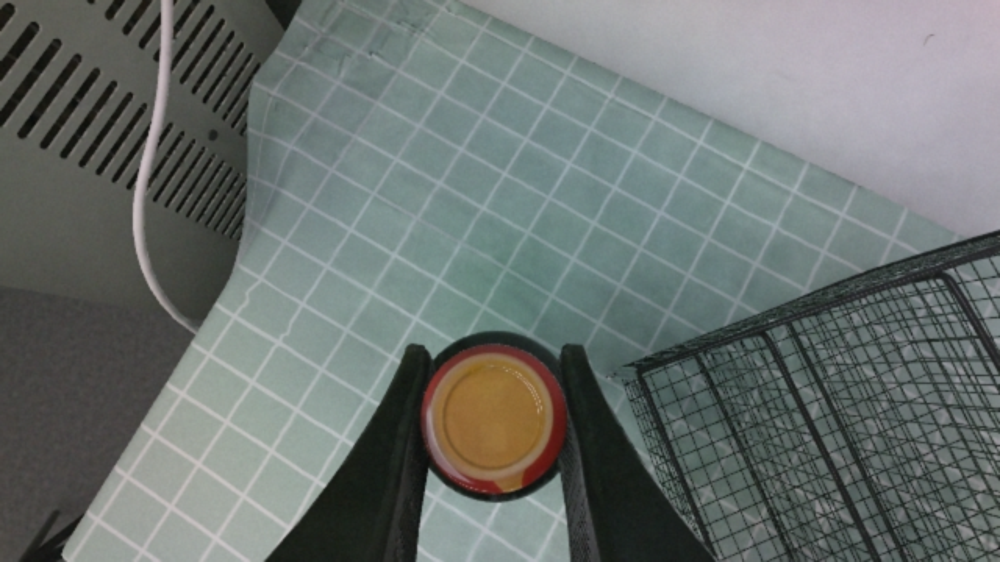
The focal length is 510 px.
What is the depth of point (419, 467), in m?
0.115
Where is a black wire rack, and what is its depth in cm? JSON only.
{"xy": [919, 275], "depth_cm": 25.4}
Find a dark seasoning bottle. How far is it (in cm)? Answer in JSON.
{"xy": [488, 417], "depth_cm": 10.9}
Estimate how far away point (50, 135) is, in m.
0.384
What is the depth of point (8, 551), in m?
1.128
